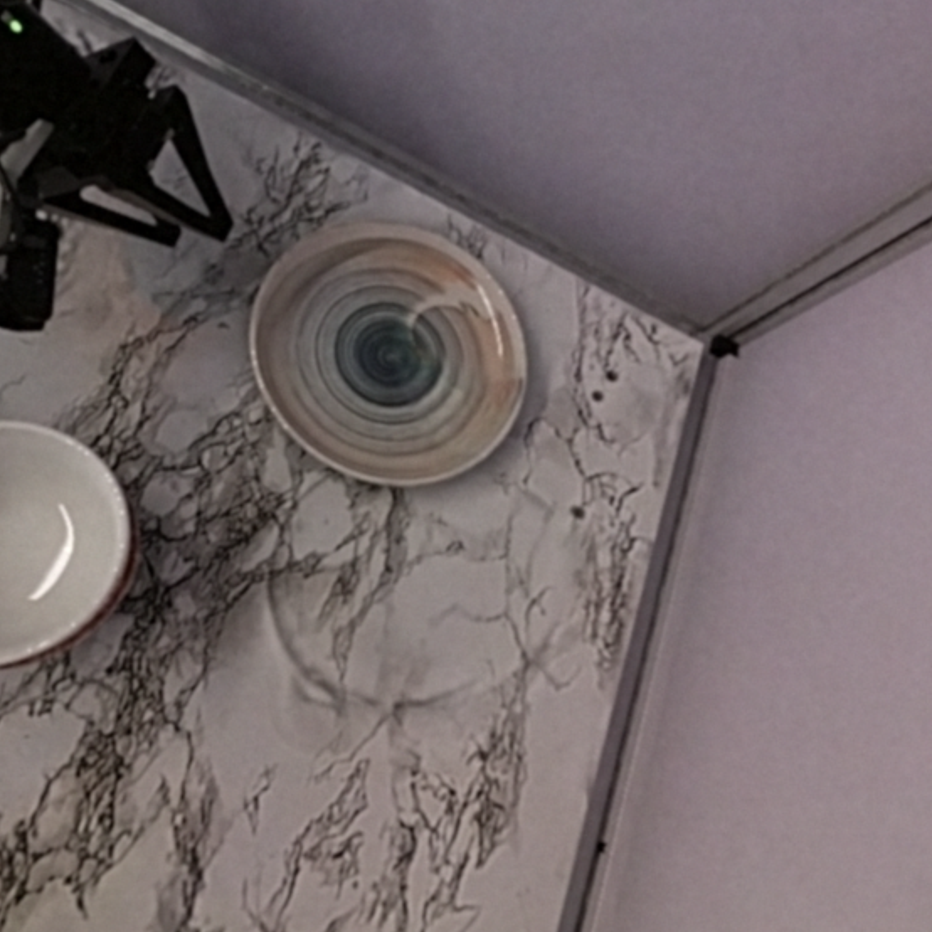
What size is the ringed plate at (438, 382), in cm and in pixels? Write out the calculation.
True span: about 19.4 cm
Edges: (251, 352), (526, 352)
Span in pixels = 526 - 251 = 275 px
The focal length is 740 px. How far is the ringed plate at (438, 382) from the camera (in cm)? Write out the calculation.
Distance = focal length * true span / span in pixels = 740 * 19.4 / 275 = 52.2 cm
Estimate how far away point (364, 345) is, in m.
0.52
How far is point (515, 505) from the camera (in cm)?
53.9
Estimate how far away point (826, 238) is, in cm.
56.0
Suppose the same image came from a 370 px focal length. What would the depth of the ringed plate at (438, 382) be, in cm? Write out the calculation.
Distance = focal length * true span / span in pixels = 370 * 19.4 / 275 = 26.1 cm
